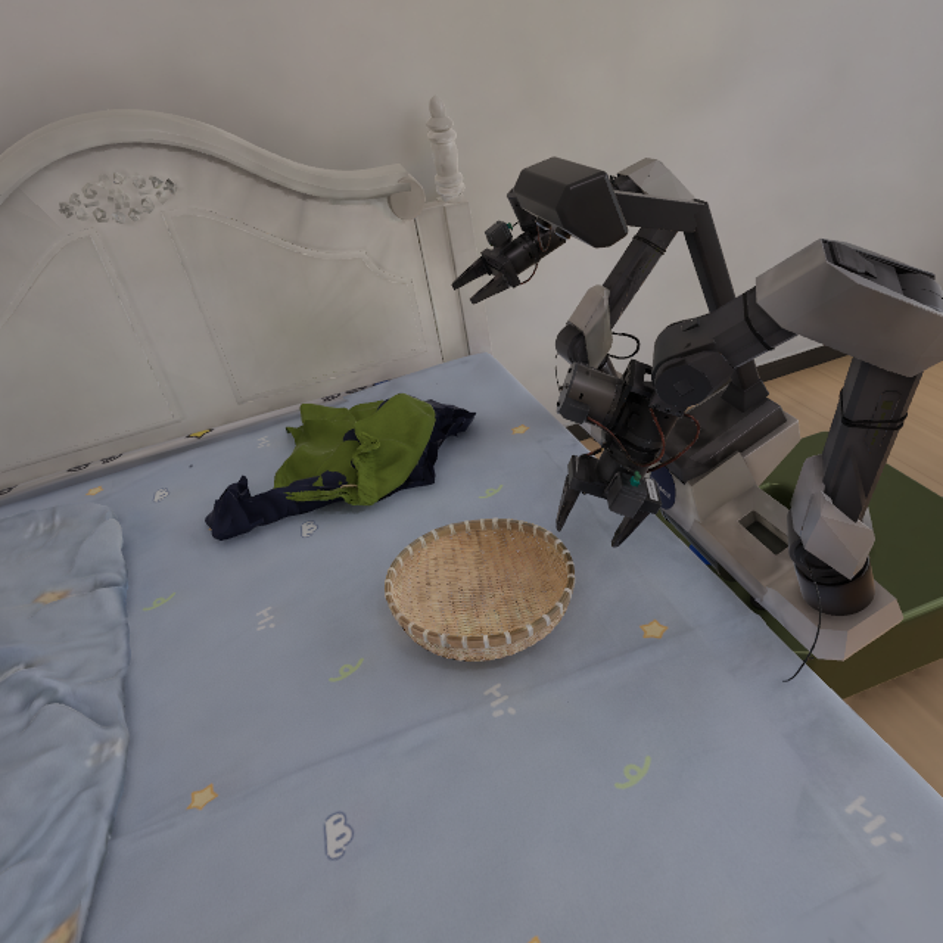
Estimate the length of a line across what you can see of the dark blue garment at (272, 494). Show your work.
True size ≈ 28.2 cm
Edges: (204, 517), (339, 473)
Apparent size = sqrt((339 - 204)^2 + (517 - 473)^2) = 142 px
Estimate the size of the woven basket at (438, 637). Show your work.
True size ≈ 27.3 cm
Edges: (384, 590), (573, 590)
Apparent size = 573 - 384 = 189 px
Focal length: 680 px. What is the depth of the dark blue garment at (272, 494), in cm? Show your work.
Depth = focal length * true size / apparent size = 680 * 28.2 / 142 = 135.0 cm
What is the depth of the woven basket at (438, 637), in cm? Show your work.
Depth = focal length * true size / apparent size = 680 * 27.3 / 189 = 98.2 cm
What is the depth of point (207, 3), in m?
1.365
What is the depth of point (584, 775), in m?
0.798
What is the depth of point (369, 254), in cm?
162.7
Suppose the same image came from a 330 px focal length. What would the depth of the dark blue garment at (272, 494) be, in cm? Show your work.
Depth = focal length * true size / apparent size = 330 * 28.2 / 142 = 65.5 cm
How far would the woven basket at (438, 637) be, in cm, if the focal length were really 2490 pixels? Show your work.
Depth = focal length * true size / apparent size = 2490 * 27.3 / 189 = 359.7 cm
